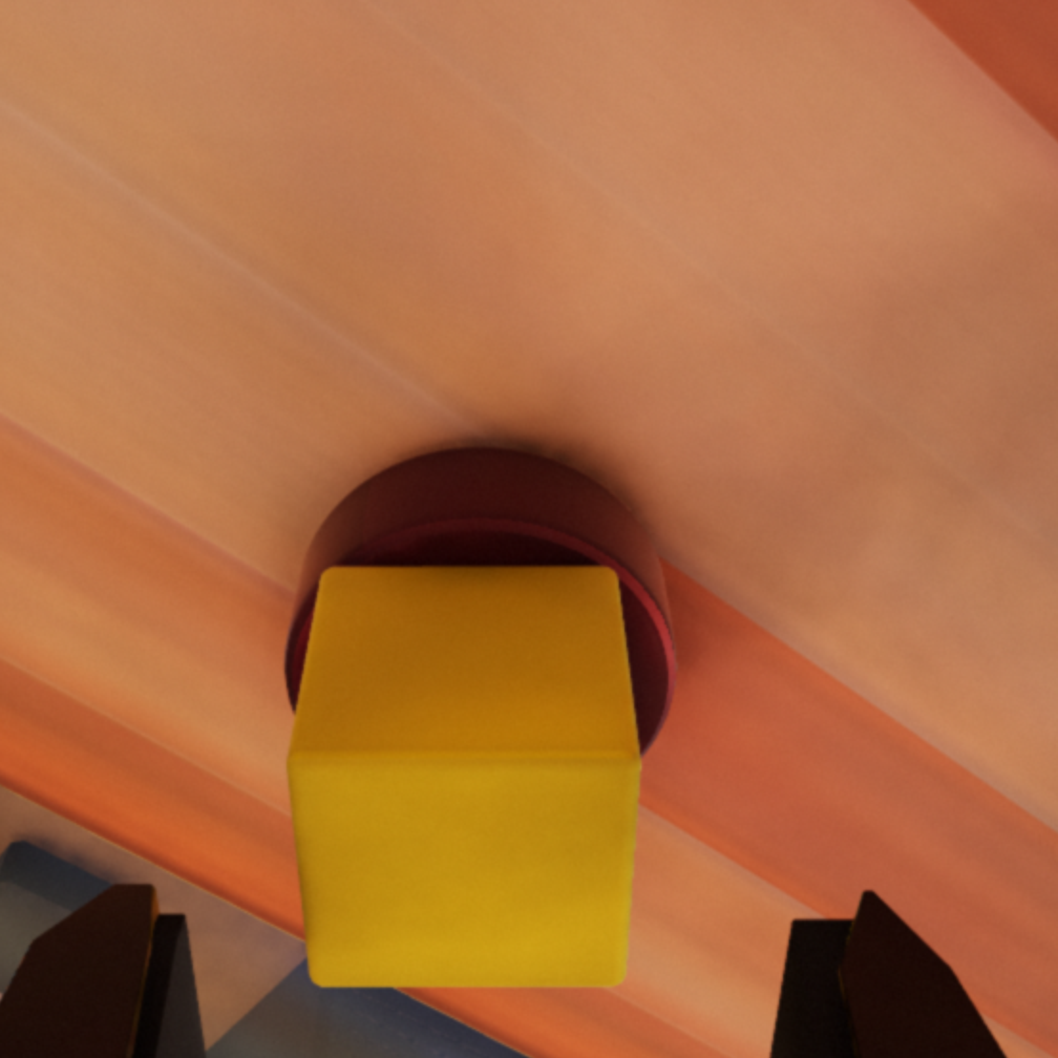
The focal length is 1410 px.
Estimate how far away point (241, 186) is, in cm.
13.8
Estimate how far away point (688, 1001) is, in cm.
20.3
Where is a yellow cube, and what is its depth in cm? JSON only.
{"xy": [514, 678], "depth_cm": 12.5}
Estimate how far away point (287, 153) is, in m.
0.136
